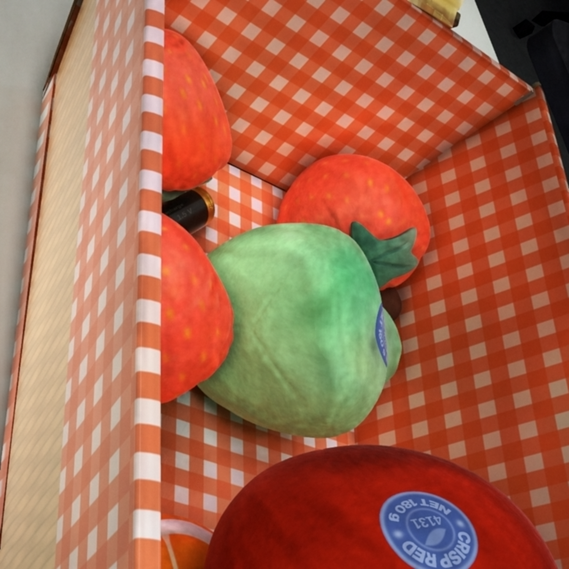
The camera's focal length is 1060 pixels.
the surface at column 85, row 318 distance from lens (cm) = 24
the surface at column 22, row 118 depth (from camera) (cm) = 34
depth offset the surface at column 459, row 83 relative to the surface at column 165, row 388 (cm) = 9
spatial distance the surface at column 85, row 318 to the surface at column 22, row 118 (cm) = 13
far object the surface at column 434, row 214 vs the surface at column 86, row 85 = surface at column 434, row 214
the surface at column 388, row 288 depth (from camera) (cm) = 38
